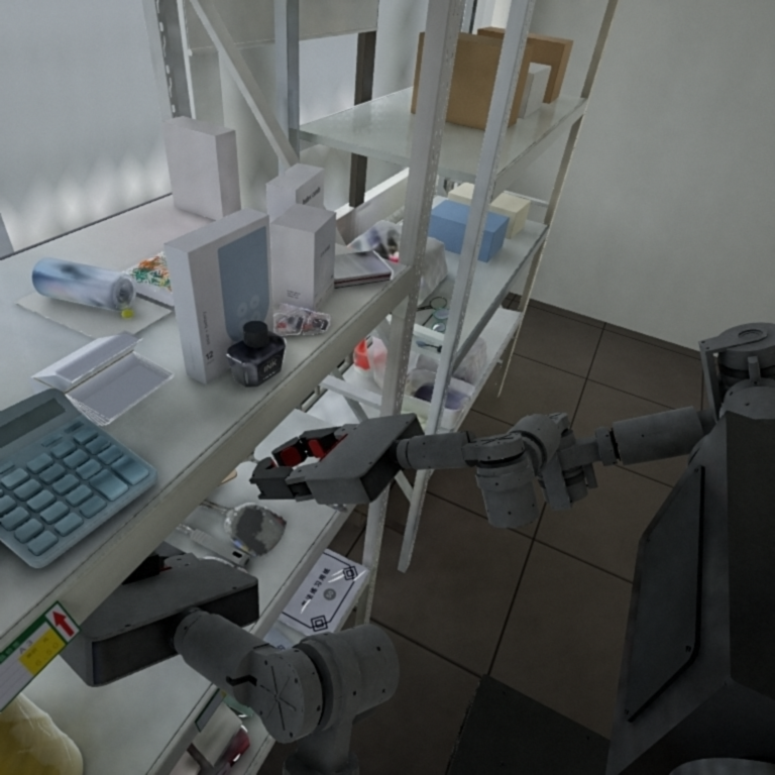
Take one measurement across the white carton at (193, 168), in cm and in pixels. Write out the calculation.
True size: about 12.2 cm
Edges: (168, 170), (237, 165)
Size in the image = sqrt((237 - 168)^2 + (170 - 165)^2) = 69 px
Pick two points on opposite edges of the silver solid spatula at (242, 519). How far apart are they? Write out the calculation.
True size: about 13.7 cm
Edges: (215, 503), (278, 542)
Size in the image = sqrt((278 - 215)^2 + (542 - 503)^2) = 74 px
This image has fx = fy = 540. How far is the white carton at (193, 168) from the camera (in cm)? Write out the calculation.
Distance from the camera = focal length * true size / size in the image = 540 * 12.2 / 69 = 95.5 cm
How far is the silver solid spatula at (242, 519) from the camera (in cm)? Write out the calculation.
Distance from the camera = focal length * true size / size in the image = 540 * 13.7 / 74 = 100.0 cm
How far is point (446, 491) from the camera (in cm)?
226.8
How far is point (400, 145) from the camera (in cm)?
123.0
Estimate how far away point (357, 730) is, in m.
1.554
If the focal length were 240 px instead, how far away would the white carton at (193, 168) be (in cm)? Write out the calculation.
Distance from the camera = focal length * true size / size in the image = 240 * 12.2 / 69 = 42.4 cm
